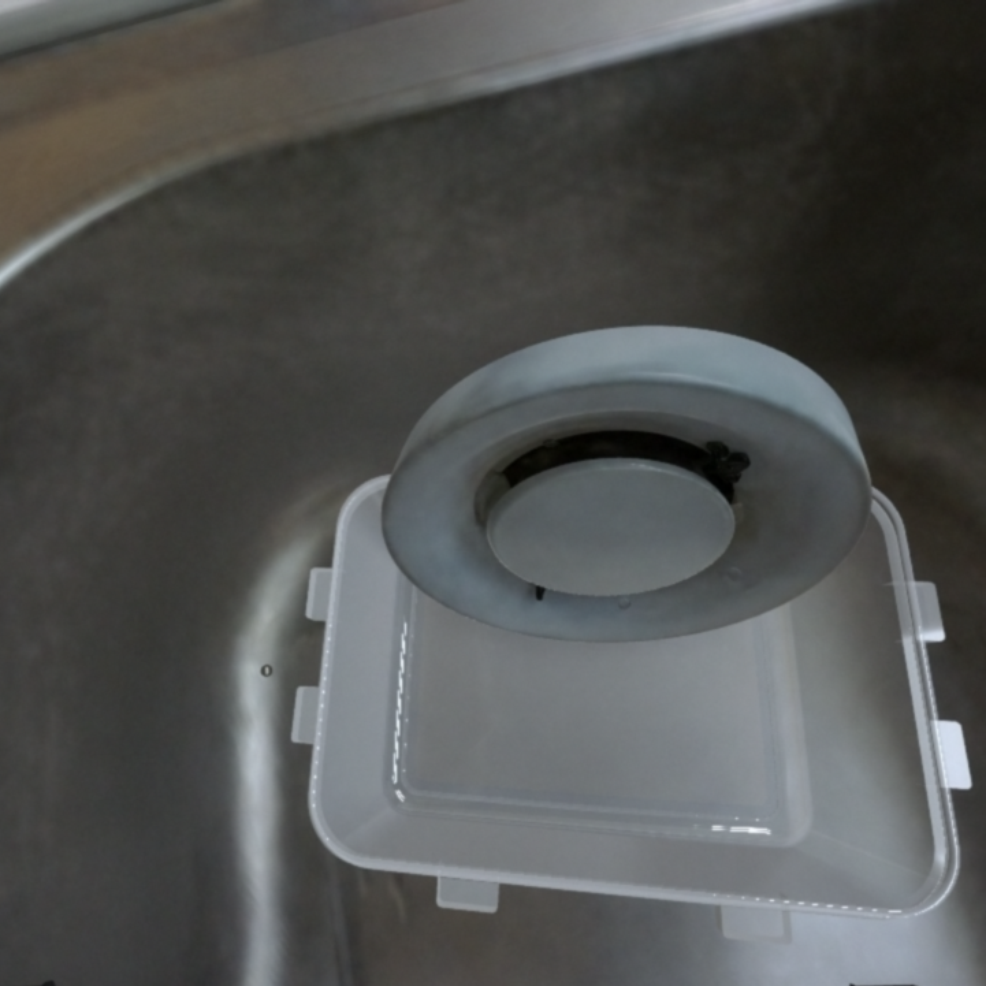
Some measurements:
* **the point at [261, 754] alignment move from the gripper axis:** left by 76 millimetres, then down by 79 millimetres
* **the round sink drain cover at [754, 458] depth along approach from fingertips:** 104 millimetres
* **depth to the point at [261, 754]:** 262 millimetres
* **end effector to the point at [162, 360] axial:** 123 millimetres
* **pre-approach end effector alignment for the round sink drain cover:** right by 87 millimetres, then up by 53 millimetres
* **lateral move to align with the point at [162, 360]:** left by 83 millimetres
